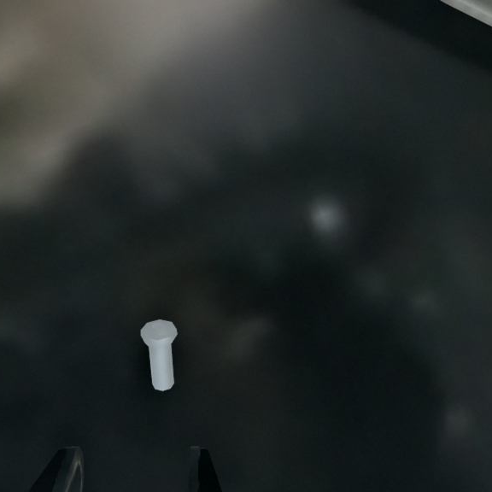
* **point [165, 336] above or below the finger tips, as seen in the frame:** above
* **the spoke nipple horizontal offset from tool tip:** right 0.2 cm
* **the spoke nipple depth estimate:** 10.2 cm
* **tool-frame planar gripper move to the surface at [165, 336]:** right 0.3 cm; up 0.6 cm
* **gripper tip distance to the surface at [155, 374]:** 2.0 cm
